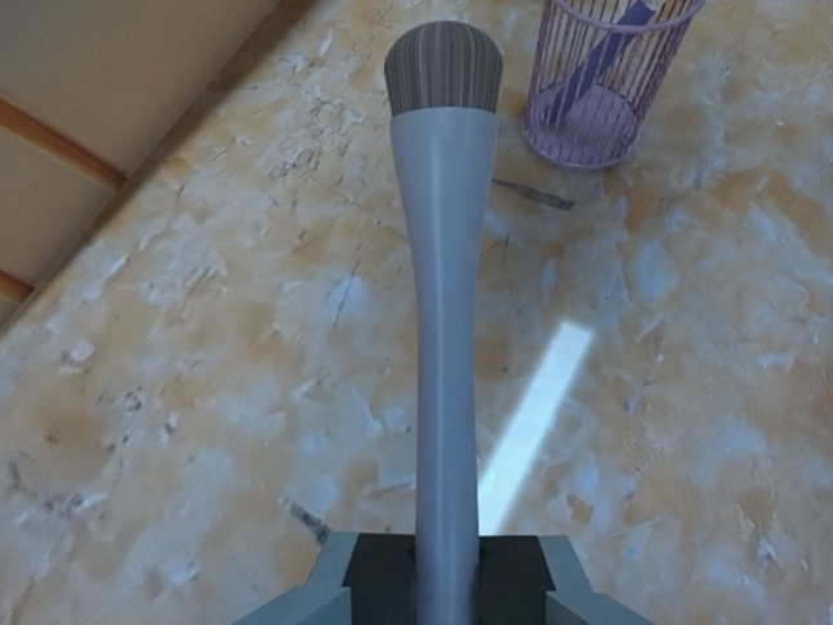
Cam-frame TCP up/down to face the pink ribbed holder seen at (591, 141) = up
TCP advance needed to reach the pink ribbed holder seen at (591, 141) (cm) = 26.2
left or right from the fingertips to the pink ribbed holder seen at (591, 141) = right
